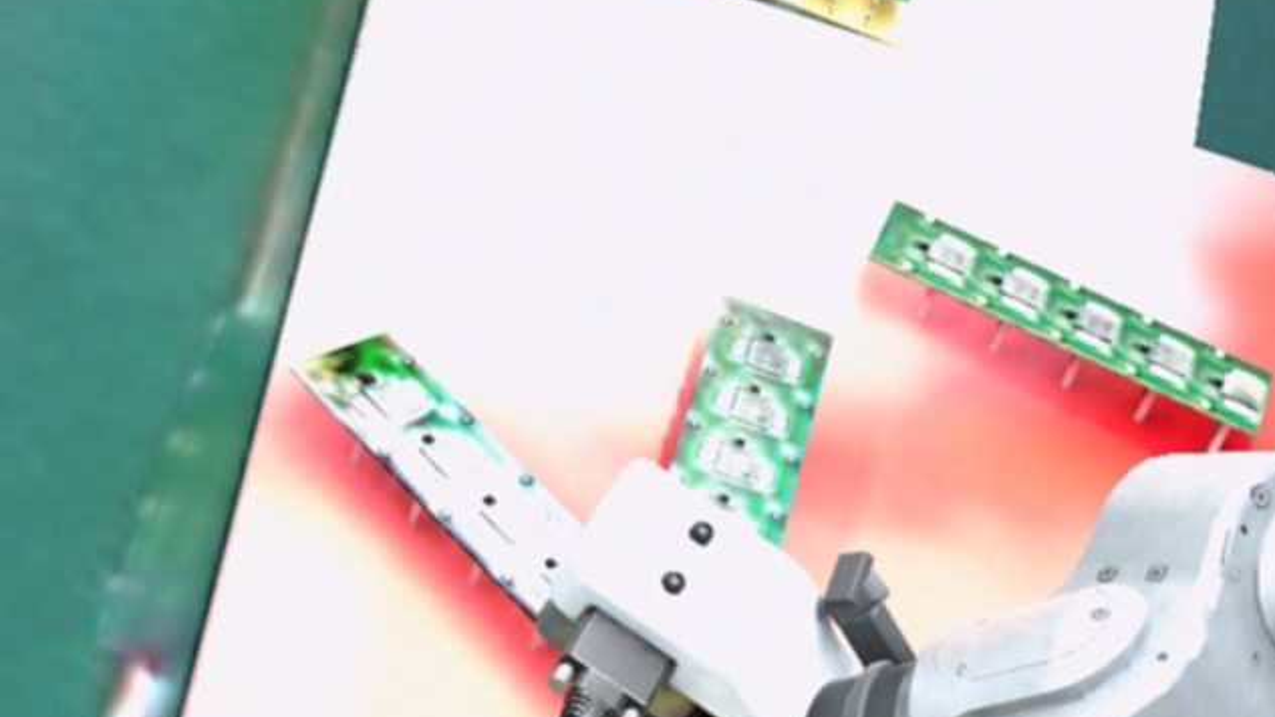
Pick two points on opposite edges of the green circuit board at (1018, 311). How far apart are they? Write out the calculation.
Real size ≈ 15.5 cm
Edges: (874, 244), (1260, 424)
Size in pixels = √((1260 - 874)² + (424 - 244)²) = 426 px
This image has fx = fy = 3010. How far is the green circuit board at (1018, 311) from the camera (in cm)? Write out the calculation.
Distance from the camera = focal length · real size / size in pixels = 3010 · 15.5 / 426 = 109.5 cm
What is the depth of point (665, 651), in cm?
68.0
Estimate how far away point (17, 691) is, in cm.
85.7
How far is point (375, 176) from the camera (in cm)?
107.5
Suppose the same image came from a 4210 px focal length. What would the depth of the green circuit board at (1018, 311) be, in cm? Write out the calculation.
Distance from the camera = focal length · real size / size in pixels = 4210 · 15.5 / 426 = 153.2 cm
